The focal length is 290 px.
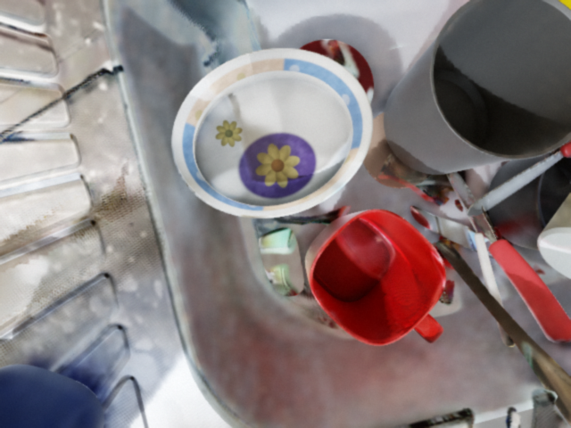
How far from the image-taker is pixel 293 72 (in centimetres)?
22.1

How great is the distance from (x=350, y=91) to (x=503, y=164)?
0.696 ft

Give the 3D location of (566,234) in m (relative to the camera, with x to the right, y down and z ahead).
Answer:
(0.191, 0.014, 0.199)

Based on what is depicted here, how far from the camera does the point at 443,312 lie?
283 millimetres

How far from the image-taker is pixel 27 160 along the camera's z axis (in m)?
0.17

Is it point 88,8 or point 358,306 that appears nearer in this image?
point 88,8

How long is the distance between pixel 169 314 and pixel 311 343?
0.16m

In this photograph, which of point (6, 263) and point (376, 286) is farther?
point (376, 286)

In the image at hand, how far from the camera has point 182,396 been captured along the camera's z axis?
0.16m

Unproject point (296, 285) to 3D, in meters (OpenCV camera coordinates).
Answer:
(0.011, 0.074, 0.301)

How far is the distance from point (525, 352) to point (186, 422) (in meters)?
0.21

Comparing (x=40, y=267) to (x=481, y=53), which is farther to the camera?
(x=481, y=53)

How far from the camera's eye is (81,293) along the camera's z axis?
0.542 feet

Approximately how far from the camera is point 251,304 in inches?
11.45

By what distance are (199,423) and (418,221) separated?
258 millimetres

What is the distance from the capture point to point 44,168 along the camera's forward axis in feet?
0.54

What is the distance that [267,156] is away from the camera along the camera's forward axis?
0.24 meters

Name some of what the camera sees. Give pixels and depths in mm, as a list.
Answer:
- red mug [386, 298]: 266 mm
- knife [508, 258]: 242 mm
- long brownish utensil [541, 366]: 179 mm
